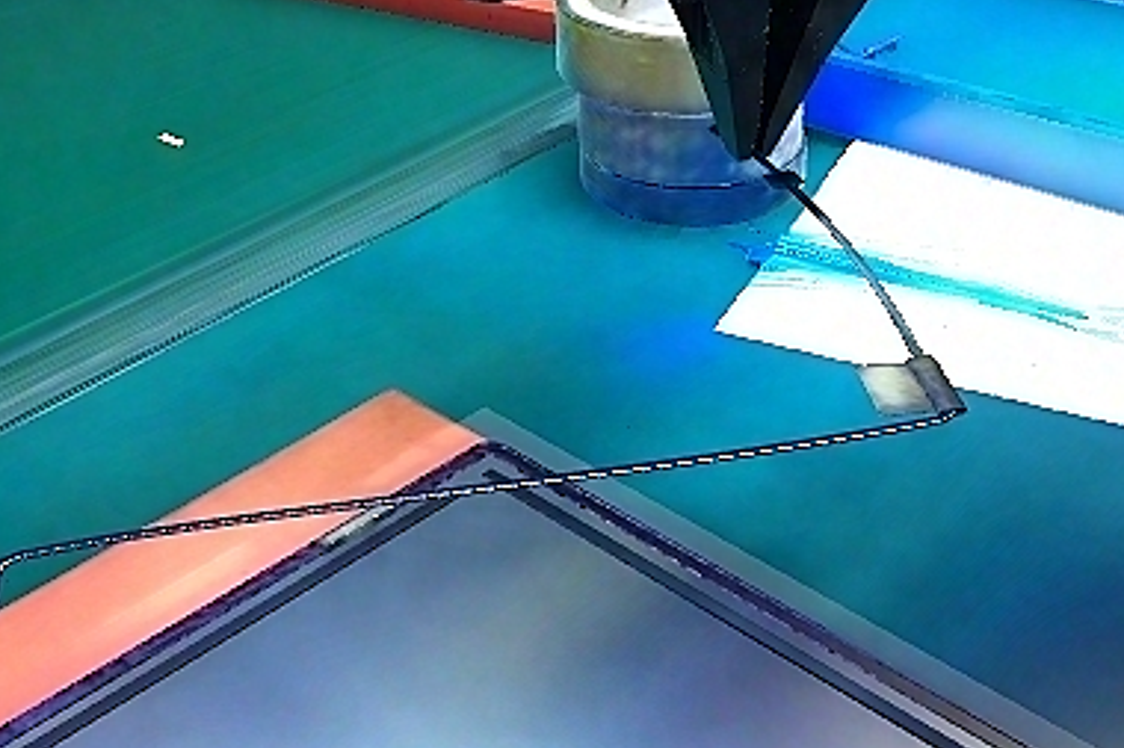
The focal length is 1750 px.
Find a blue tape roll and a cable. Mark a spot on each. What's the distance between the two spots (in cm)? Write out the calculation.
Blue tape roll: pixel (655, 202), depth ≈ 74.2 cm
Cable: pixel (909, 391), depth ≈ 40.2 cm
Offset in the image plane ≈ 4.1 cm
Depth offset = 74.2 - 40.2 = 34.0 cm
Total distance = √(offset in the image plane² + depth offset²) = √(4.1² + 34.0²) = 34.2 cm
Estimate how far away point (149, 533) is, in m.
0.37
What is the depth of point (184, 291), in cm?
71.4
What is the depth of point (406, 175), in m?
0.80
